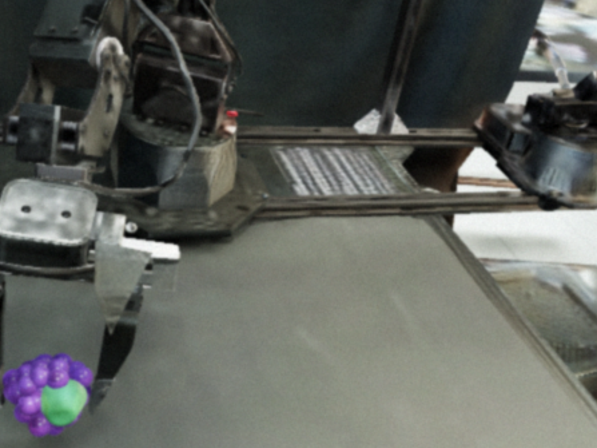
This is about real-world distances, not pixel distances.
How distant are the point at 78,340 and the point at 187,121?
256 mm

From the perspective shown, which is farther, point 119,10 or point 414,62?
point 414,62

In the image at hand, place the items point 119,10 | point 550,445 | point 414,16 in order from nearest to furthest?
point 119,10, point 550,445, point 414,16

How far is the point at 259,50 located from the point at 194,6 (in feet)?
1.025

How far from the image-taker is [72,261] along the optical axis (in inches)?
14.95

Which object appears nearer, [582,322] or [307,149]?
[307,149]

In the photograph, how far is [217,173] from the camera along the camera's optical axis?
78.0cm

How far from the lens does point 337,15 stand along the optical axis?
3.290ft

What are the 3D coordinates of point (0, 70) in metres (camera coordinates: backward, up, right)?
(-0.912, 0.185, -0.359)

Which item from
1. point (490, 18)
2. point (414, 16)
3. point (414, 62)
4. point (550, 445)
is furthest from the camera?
point (490, 18)

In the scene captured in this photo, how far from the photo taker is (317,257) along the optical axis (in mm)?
802

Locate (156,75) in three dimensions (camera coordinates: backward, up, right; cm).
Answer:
(-75.3, 14.6, -14.0)

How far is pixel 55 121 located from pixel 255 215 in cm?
41.3

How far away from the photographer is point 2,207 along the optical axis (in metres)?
0.380

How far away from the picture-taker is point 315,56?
1.041 metres

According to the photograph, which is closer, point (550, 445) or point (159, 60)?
point (550, 445)

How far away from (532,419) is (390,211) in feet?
1.034

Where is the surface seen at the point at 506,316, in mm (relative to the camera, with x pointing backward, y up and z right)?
(-778, -93, 210)

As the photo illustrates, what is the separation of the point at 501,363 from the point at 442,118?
0.519 metres

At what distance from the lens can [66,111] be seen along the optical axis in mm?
446

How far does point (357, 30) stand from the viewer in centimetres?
101.3

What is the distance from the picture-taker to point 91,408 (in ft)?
1.623

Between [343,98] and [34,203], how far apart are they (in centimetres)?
72.9
